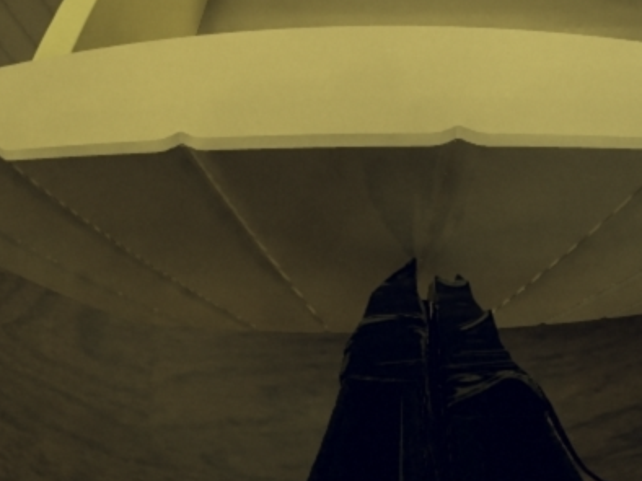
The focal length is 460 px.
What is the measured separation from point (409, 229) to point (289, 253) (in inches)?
0.89

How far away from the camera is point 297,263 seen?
3.27 inches

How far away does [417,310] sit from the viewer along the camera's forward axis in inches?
2.52

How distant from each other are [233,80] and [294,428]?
0.909 feet

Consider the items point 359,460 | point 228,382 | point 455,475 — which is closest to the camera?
point 455,475

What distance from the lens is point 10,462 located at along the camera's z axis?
11.62 inches

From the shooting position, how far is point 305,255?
7.8cm

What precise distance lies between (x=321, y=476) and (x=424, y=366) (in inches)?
0.77

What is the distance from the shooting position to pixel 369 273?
0.289ft

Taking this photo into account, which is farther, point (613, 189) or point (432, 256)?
point (432, 256)

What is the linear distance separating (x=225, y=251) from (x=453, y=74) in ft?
0.163

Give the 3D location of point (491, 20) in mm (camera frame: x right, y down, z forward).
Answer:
(64, -84, 153)

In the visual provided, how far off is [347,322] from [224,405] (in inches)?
7.35

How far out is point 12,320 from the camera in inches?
13.17

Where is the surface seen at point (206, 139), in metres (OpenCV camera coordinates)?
(-0.012, -0.010, 0.045)

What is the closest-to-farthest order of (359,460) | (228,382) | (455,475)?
(455,475), (359,460), (228,382)

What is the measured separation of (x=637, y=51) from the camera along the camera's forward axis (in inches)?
1.68

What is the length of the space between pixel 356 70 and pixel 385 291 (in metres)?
0.035

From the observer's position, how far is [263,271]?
0.296 ft

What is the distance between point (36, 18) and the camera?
179 millimetres

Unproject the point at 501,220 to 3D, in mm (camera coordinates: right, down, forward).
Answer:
(25, -2, 60)

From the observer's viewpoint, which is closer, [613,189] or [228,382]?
[613,189]
